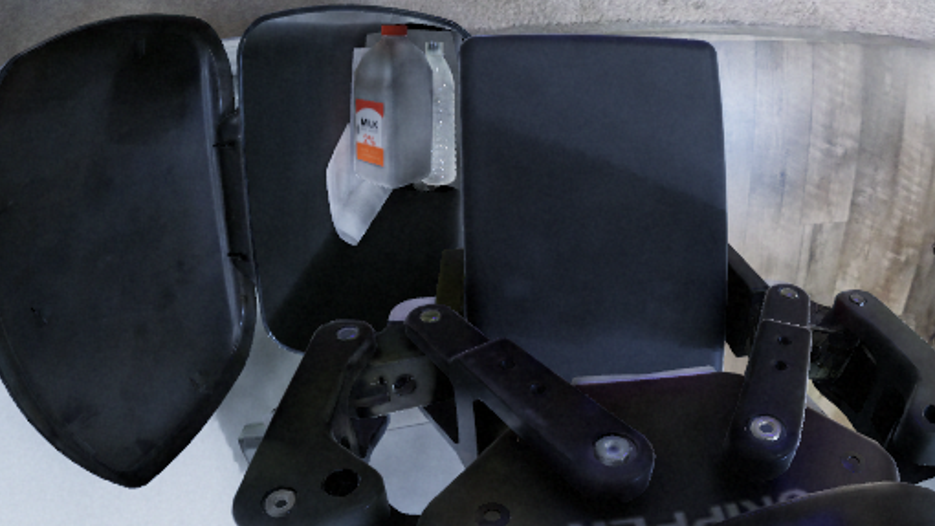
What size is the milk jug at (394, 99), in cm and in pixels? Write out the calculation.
Actual size ≈ 23.1 cm
Opposite edges: (394, 36), (394, 188)
Size in the image = 188 − 36 = 152 px
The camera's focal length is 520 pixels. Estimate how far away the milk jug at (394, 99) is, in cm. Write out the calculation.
Distance = focal length × actual size ÷ size in the image = 520 × 23.1 ÷ 152 = 79.0 cm
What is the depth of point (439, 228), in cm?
89.9
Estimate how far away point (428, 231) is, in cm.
88.8
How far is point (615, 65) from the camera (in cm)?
13.2
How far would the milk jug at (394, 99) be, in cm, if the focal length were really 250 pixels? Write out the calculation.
Distance = focal length × actual size ÷ size in the image = 250 × 23.1 ÷ 152 = 38.0 cm
